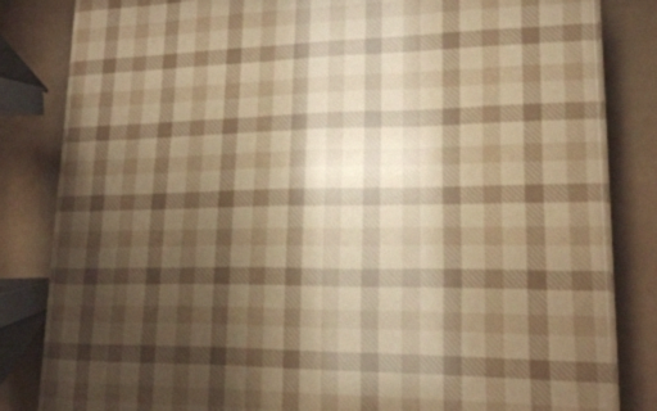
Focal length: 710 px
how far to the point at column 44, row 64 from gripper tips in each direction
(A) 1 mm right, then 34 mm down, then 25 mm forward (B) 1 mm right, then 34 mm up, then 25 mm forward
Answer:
B
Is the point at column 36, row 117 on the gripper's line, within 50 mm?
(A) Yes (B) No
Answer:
A
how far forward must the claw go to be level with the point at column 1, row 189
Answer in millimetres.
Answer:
19 mm
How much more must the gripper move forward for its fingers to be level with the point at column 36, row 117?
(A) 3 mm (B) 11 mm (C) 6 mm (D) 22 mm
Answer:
D
